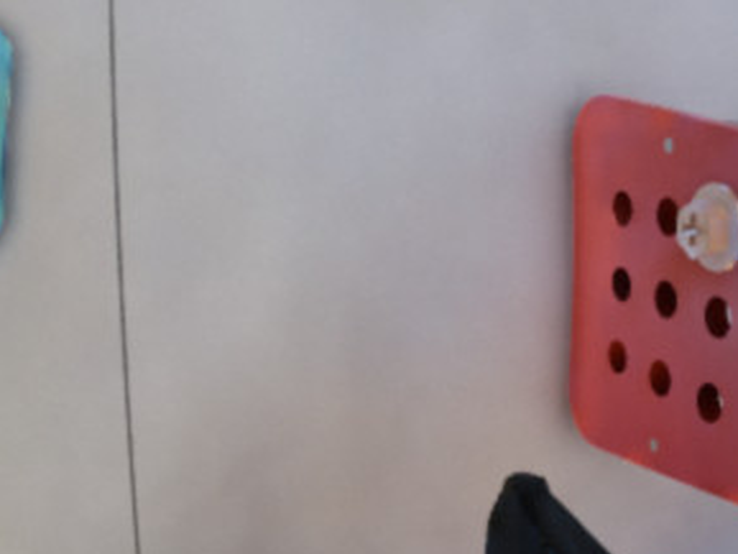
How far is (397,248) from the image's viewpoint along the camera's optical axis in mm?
356

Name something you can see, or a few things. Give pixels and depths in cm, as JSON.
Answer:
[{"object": "bolt", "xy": [716, 208], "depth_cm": 26.1}]

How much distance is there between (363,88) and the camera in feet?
1.11

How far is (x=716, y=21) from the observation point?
38.9 centimetres

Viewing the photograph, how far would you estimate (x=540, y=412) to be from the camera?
1.295ft

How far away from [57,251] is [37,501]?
0.13 m

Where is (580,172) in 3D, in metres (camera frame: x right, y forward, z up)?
(0.108, 0.365, 0.050)

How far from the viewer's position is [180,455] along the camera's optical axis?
34.6 cm

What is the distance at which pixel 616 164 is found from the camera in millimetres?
333

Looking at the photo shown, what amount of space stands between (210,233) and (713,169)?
21.6cm

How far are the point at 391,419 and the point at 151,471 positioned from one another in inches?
4.74

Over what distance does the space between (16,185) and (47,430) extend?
0.12 meters

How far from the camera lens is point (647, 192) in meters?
0.31

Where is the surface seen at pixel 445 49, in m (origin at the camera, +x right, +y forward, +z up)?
(0.039, 0.347, 0.107)

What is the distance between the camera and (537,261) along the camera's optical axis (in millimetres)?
378
